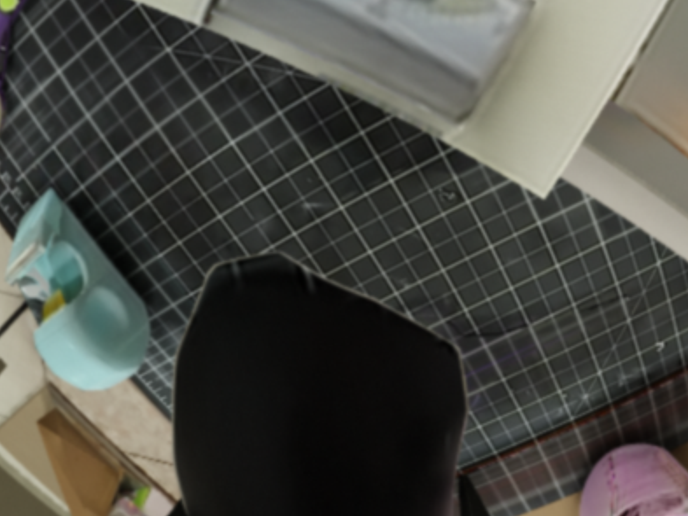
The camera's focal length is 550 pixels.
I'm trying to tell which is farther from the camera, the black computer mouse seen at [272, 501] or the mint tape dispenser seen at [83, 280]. the mint tape dispenser
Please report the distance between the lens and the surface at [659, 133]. approx. 11.5 cm
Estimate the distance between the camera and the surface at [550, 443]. approx. 30.0 cm
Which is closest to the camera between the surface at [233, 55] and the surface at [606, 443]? the surface at [233, 55]
